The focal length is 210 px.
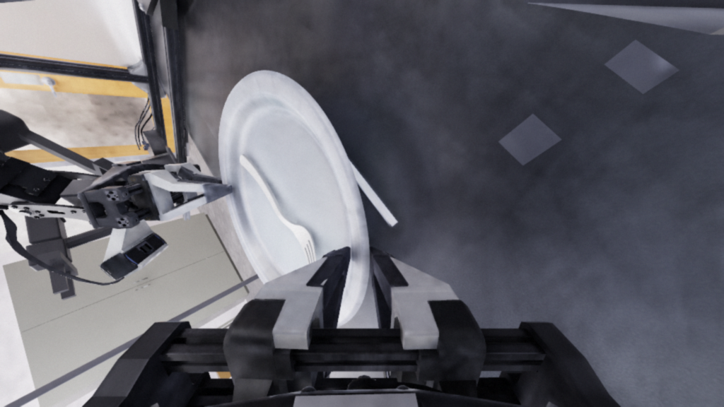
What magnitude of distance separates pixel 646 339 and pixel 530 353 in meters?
0.095

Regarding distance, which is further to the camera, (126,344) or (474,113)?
(126,344)

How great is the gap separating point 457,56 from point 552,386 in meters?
0.156

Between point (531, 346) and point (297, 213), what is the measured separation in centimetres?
20.3

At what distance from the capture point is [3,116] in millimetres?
472

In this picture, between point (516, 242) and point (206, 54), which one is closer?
point (516, 242)

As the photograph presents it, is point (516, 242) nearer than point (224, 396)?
No

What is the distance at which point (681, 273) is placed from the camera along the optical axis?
9.4 centimetres

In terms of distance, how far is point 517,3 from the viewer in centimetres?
10.3

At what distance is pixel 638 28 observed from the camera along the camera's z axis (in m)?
0.083

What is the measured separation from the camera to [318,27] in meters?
0.181

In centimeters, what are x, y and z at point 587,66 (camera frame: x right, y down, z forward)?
(10.0, -6.1, 9.4)

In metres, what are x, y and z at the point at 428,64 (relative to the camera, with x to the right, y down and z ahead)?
(0.042, -0.088, 0.135)

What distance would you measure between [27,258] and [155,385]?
1.294ft

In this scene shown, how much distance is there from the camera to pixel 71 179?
0.918 feet

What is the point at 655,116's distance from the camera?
0.087 meters

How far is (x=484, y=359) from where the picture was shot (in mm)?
69

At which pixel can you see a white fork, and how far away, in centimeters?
(310,252), 21.4 centimeters
